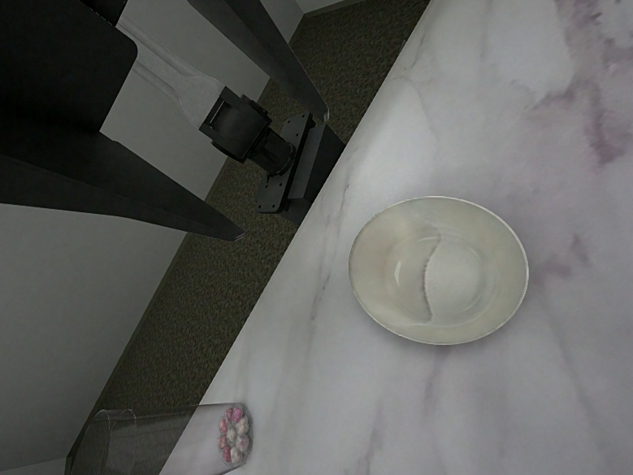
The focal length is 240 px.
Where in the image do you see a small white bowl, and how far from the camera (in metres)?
(452, 259), 0.222 metres

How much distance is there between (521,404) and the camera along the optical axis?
17.1cm

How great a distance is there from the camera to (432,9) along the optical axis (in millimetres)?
345

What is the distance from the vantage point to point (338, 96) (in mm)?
1791

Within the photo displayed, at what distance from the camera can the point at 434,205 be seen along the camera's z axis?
20.7 cm

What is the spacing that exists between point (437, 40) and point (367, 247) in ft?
0.977

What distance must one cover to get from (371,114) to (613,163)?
0.809 feet

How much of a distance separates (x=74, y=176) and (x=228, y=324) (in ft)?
6.019

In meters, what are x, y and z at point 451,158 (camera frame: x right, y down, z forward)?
(0.137, -0.082, 0.256)

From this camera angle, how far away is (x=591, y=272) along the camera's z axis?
17.1cm

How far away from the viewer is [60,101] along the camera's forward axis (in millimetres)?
83

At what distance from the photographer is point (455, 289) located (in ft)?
0.700

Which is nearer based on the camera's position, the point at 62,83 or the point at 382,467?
the point at 62,83

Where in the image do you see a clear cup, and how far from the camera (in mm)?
(119,442), 195 mm

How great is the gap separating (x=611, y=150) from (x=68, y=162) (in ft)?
1.013

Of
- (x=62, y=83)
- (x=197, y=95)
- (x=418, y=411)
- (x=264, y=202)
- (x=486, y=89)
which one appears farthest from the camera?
(x=264, y=202)

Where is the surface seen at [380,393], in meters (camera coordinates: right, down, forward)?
(0.056, 0.139, 0.224)

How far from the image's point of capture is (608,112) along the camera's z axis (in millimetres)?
193

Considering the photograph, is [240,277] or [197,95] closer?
[197,95]
